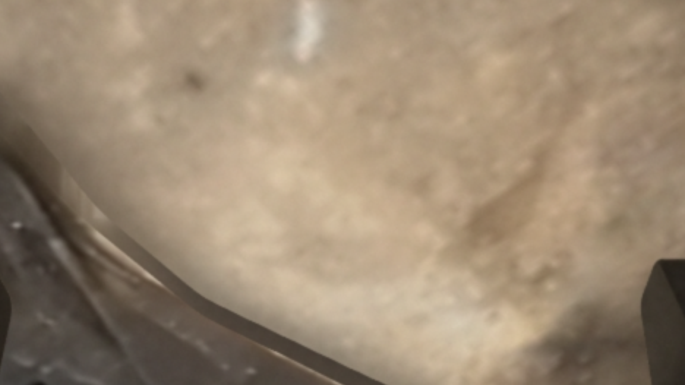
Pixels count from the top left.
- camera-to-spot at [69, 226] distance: 20.4 cm
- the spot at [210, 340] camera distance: 22.0 cm
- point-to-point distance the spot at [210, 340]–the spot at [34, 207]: 5.8 cm
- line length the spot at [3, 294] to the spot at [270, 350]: 12.0 cm
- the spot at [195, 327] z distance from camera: 21.8 cm
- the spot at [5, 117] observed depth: 19.6 cm
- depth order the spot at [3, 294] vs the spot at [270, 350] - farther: the spot at [270, 350]
